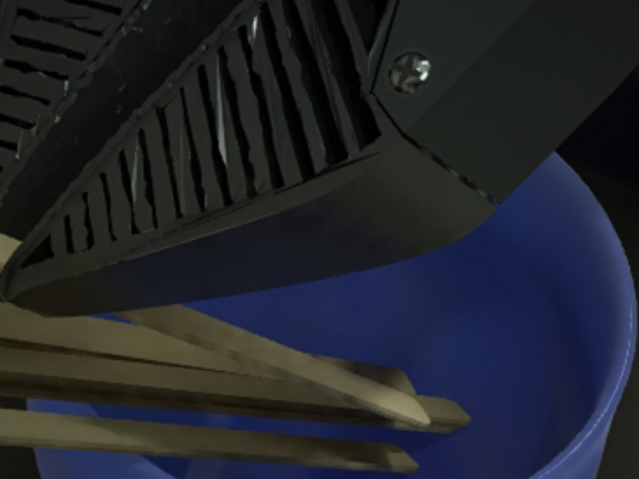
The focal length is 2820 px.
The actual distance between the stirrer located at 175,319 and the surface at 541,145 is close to 6.3 centimetres.
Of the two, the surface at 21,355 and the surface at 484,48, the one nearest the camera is the surface at 484,48.
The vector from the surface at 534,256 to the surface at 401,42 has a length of 13.4 centimetres.
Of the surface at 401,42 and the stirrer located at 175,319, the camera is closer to the surface at 401,42.
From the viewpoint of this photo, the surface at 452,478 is 43.9 centimetres away.
